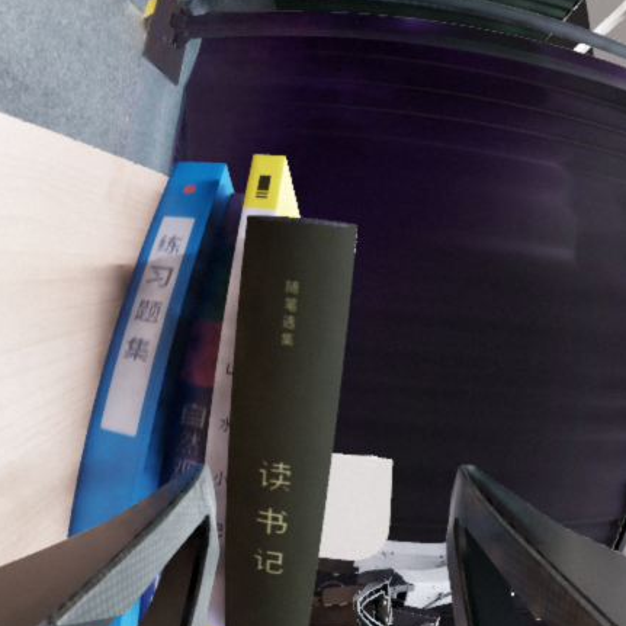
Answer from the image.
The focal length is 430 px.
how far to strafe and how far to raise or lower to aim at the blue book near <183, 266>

Left 6.3cm; up 2.7cm

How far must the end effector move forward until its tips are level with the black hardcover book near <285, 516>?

Around 2.5cm

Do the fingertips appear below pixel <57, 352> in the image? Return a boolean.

True

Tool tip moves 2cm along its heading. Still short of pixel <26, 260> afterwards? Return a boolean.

True

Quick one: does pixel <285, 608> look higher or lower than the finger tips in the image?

Lower

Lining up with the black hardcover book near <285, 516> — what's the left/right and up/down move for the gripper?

Left 1.4cm; down 3.7cm

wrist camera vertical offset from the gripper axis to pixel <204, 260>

Up 2.6cm

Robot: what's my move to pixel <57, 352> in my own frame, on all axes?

Left 9.4cm; up 1.2cm; forward 4.1cm

